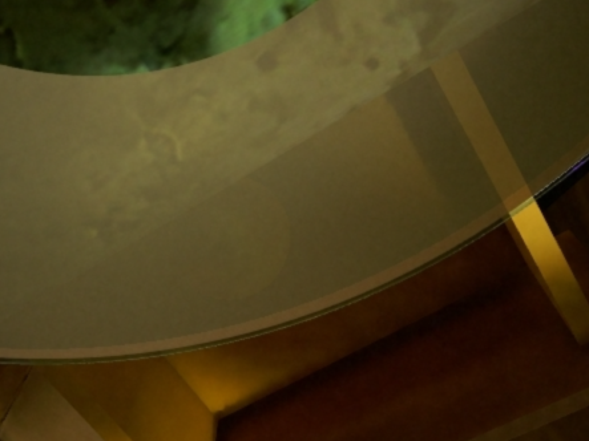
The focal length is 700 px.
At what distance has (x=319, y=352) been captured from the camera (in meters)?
0.466

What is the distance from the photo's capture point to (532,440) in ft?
4.829

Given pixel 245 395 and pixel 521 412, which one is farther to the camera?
pixel 245 395

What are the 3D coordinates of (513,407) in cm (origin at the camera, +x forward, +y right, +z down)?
(36.4, 11.4, 9.7)

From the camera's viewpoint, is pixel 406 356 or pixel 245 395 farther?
pixel 245 395

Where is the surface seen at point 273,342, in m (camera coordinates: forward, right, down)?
(0.462, -0.014, 0.080)

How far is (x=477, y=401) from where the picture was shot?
1.248 feet

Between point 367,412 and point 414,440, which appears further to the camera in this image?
point 367,412

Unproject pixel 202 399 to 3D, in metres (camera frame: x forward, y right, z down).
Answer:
(0.481, -0.063, 0.123)

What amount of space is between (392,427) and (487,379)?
0.060 metres

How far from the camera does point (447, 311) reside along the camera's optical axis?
46.0cm

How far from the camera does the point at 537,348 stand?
0.389 metres

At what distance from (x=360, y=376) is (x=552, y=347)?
0.124m

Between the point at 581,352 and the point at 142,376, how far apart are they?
253 mm

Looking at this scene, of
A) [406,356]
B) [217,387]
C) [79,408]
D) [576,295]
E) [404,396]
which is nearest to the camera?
[576,295]

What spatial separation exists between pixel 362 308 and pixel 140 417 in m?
0.153

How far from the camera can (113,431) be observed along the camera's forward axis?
38.2 centimetres

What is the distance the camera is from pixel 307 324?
0.456 meters

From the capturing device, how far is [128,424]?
38.9 cm

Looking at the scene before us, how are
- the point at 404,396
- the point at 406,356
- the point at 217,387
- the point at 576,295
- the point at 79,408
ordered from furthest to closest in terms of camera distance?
1. the point at 217,387
2. the point at 406,356
3. the point at 404,396
4. the point at 79,408
5. the point at 576,295

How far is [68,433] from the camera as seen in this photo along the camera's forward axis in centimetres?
43.1

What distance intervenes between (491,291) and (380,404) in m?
0.104

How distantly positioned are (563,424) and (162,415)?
1.246m
